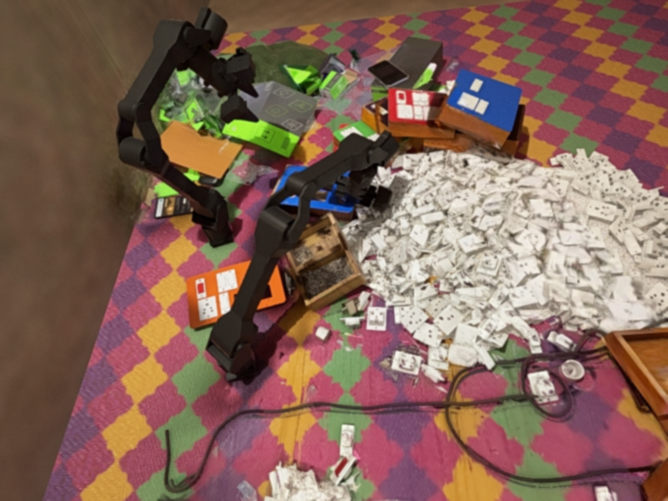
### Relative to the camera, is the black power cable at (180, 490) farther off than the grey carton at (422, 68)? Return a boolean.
false

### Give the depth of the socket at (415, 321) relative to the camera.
34.6 inches

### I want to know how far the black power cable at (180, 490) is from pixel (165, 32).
35.3 inches

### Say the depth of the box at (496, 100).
39.5 inches

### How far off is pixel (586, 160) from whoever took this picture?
41.5 inches

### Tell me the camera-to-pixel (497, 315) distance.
33.3 inches

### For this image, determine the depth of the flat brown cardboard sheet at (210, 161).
50.2 inches

